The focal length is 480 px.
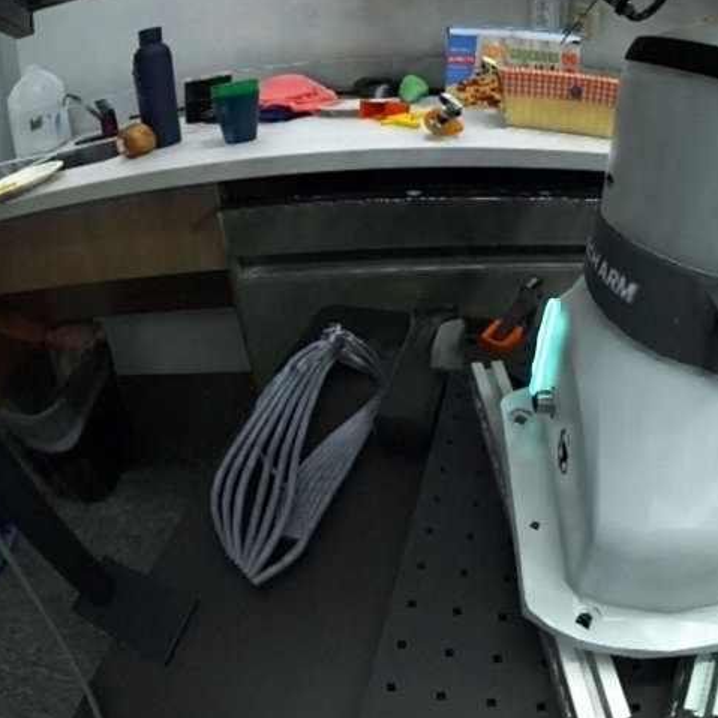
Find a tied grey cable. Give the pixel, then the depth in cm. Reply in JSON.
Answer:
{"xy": [320, 484], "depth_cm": 32.2}

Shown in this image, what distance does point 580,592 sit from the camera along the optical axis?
0.593ft

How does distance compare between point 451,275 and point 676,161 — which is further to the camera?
point 451,275

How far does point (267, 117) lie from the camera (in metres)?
0.821

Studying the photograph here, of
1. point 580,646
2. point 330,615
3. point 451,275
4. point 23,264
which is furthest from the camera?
point 23,264

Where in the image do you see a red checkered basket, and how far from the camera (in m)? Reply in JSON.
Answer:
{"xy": [526, 108], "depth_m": 0.656}

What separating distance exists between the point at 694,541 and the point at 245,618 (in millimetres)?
244

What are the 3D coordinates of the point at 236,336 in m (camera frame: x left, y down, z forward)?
(0.415, -0.071, 1.565)

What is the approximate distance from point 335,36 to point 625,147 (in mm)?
1106

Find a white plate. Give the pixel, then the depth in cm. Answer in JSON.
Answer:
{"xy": [35, 182], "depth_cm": 64.5}

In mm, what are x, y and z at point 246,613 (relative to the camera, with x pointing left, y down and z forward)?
(73, 154, 258)

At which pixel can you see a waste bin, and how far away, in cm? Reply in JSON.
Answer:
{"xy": [101, 438], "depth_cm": 120.7}

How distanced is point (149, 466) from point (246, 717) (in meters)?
1.265

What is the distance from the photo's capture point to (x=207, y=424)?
4.772ft

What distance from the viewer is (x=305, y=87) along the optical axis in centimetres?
95.9

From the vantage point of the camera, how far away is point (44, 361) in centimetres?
118.1

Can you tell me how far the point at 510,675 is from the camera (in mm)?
200

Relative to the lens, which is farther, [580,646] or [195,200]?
[195,200]

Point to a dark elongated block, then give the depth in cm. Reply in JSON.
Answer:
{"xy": [424, 351], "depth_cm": 39.0}

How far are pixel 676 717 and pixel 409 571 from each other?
0.565 ft

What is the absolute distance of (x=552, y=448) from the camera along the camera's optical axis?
0.243 metres

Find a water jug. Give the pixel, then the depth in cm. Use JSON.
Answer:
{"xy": [44, 129], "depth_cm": 96.0}

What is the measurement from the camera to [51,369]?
1.213 metres
